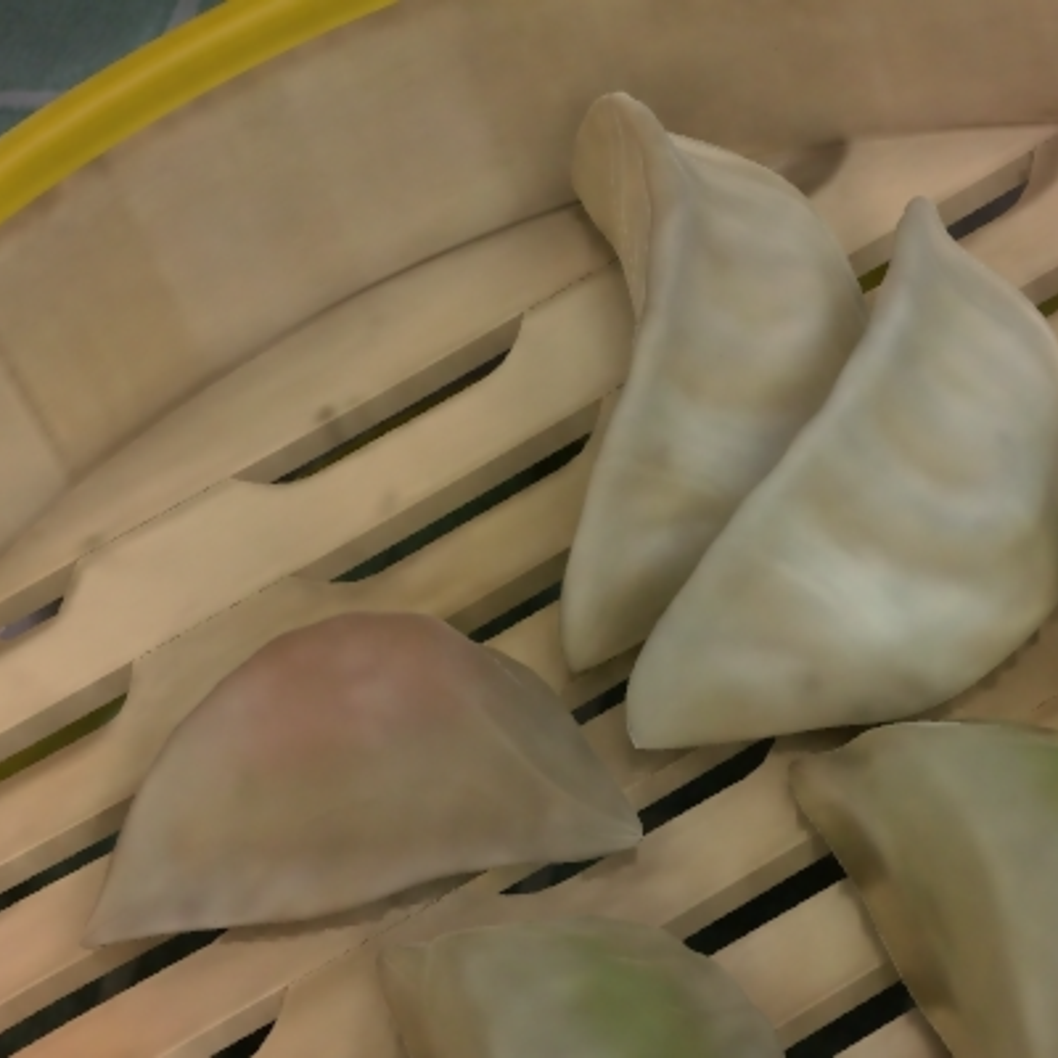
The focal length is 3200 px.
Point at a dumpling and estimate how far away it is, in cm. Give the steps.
Pixel: (294, 768)
Opposite edges: (305, 624), (365, 904)
Size in the image = √((365 − 305)² + (904 − 624)²) = 286 px
Real size ≈ 2.4 cm
Distance = focal length × real size / size in the image = 3200 × 2.4 / 286 = 26.9 cm
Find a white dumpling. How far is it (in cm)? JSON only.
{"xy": [964, 466], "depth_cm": 26.2}
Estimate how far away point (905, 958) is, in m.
0.250
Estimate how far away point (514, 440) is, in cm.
30.5
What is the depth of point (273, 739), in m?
0.271
